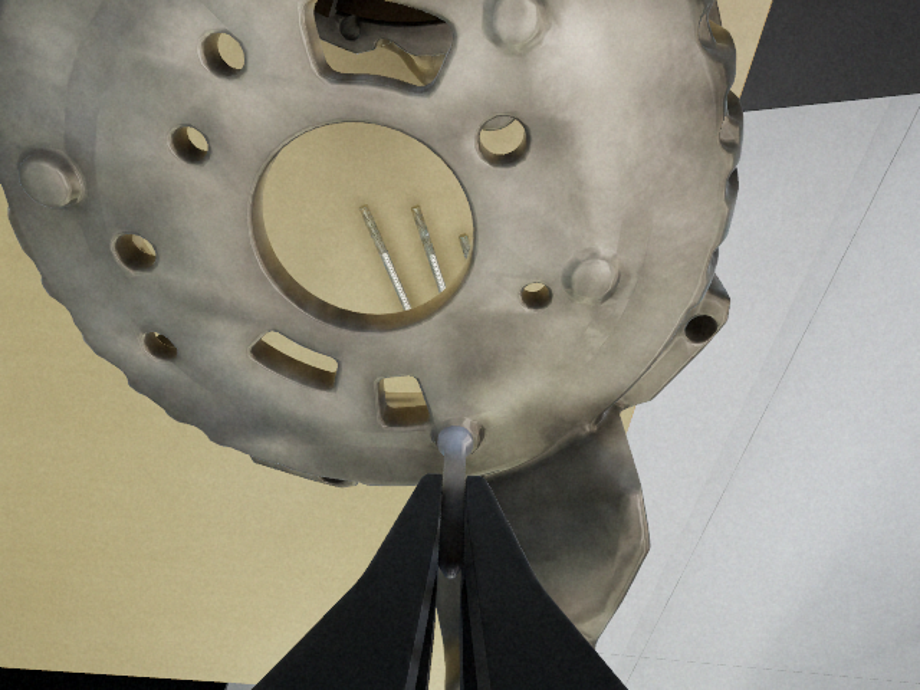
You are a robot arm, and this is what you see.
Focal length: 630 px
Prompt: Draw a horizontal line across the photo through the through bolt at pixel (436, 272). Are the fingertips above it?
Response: No.

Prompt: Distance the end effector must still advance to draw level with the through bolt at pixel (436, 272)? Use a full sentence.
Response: Only counting the approach direction, the through bolt at pixel (436, 272) is forward of the fingertip plane by 19.9 cm.

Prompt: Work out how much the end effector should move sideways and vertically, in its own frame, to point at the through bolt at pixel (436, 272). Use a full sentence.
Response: In the tool frame, pointing the fingers straight at the through bolt at pixel (436, 272) calls for a shift of 1.4 cm to the left and 4.9 cm down.

